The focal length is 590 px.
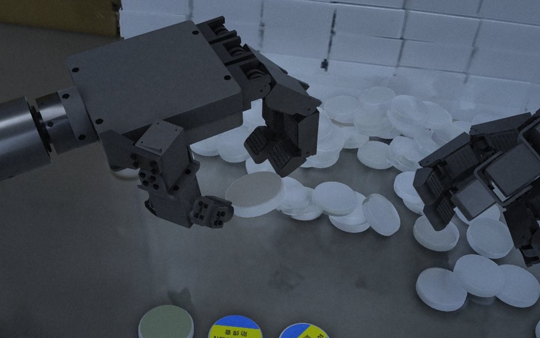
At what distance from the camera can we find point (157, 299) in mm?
587

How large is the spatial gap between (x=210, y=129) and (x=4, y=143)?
0.447 feet

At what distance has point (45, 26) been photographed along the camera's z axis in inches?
40.19

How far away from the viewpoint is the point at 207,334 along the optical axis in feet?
1.836

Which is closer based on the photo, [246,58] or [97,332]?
[246,58]

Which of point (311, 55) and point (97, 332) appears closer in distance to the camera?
point (97, 332)

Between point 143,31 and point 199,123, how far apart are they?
47.3 cm

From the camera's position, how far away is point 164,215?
41.8 cm

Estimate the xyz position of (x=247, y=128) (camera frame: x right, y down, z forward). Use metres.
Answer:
(-0.031, -0.056, 0.808)

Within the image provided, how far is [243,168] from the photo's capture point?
2.504 feet

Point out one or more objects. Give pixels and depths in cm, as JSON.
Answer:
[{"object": "bare lid", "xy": [258, 197], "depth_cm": 48.7}]

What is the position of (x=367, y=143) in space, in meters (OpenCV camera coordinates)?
(0.135, -0.036, 0.811)

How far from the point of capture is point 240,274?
62.1 cm

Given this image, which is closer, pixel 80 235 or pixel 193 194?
pixel 193 194

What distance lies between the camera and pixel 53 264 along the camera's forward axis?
611 millimetres

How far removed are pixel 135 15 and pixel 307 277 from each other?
44.5 centimetres

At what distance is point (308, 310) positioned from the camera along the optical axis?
0.593 metres

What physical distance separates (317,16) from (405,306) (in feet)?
1.339
